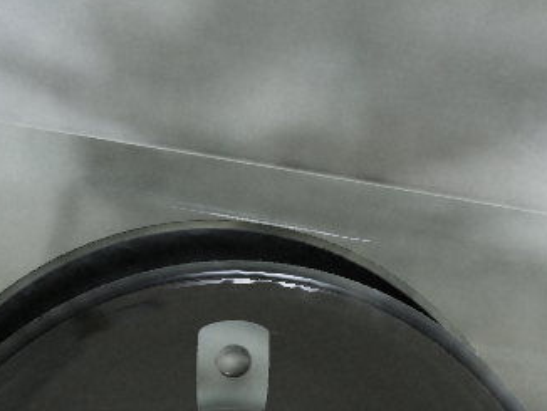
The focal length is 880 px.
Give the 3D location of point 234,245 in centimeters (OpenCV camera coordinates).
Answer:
(-1.1, 1.1, 24.3)

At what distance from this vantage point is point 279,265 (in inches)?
9.03

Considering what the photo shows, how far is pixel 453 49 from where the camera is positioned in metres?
0.19

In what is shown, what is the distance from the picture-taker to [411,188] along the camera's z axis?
0.23 meters

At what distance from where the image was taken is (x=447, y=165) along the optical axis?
21.4 centimetres

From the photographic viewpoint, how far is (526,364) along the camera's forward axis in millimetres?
345

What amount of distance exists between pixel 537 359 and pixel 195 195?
0.15m

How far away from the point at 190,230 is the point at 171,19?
0.06 m

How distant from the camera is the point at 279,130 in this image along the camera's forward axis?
21.2 centimetres

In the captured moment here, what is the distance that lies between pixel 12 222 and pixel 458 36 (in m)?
0.22

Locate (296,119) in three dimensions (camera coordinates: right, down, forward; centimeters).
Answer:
(0.5, -2.0, 20.9)

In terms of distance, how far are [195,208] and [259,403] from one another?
0.15 m

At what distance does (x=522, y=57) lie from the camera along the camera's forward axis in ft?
0.61

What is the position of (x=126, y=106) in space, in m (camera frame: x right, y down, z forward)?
(-0.035, -0.024, 0.213)

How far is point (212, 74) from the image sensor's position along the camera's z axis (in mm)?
202

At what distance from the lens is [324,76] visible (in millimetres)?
198

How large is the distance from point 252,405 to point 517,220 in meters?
0.16
